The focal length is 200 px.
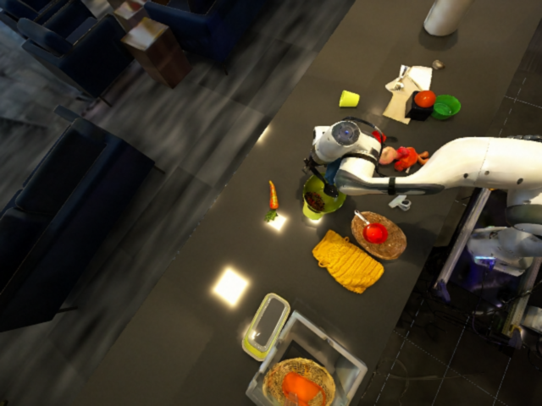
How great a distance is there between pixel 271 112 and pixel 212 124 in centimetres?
68.5

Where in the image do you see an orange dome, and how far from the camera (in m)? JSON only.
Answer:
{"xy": [419, 100], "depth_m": 0.947}

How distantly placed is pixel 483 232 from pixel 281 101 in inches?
80.74

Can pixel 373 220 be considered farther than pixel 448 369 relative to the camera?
No

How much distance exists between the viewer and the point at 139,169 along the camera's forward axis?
6.176 feet

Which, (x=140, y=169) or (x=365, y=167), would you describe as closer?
(x=365, y=167)

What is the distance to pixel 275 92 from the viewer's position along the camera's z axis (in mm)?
2331

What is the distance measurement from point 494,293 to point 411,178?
811 mm

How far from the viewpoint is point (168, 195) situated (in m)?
2.150

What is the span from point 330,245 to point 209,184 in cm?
155.6

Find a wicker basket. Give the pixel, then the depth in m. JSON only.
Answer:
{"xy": [394, 254], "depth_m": 0.843}

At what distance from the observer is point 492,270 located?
2.863 feet

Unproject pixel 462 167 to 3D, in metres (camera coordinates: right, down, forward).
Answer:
(0.412, -0.076, 0.440)

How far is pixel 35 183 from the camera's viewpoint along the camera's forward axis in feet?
4.661

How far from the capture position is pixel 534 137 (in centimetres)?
44.9

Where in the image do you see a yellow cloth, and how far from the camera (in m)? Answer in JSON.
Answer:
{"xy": [345, 269], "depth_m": 0.874}

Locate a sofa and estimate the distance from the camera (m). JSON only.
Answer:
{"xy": [90, 175], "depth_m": 1.569}

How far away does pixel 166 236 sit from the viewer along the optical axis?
6.649ft

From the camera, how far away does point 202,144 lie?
2271mm

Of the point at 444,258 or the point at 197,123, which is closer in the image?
the point at 444,258

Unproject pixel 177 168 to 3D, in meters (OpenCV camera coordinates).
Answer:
(-1.018, -0.373, 2.227)

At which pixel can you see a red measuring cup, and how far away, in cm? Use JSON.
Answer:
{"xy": [378, 230], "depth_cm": 89.9}
